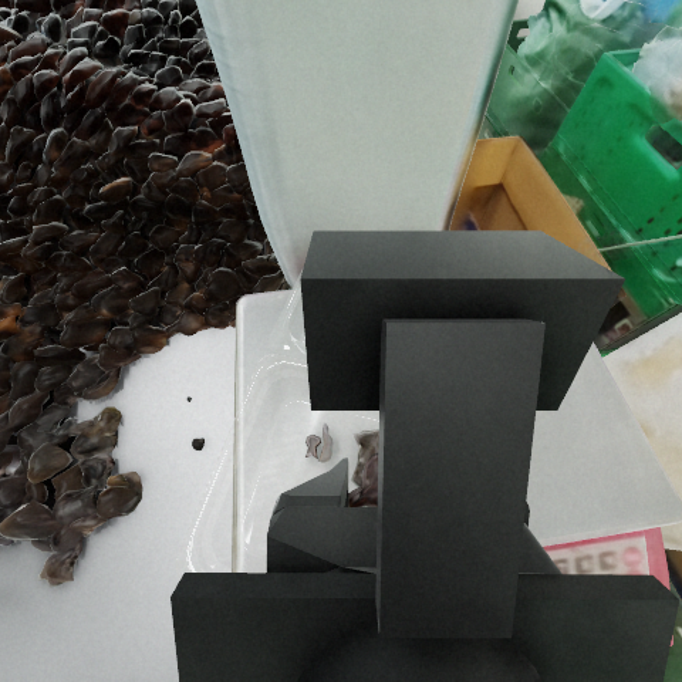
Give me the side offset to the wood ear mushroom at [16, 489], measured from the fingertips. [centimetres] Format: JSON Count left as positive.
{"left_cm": 31.4}
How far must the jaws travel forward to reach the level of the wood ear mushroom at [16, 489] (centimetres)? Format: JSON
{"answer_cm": 11.3}
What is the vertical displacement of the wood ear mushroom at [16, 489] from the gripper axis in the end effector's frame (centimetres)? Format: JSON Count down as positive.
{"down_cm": 9.0}
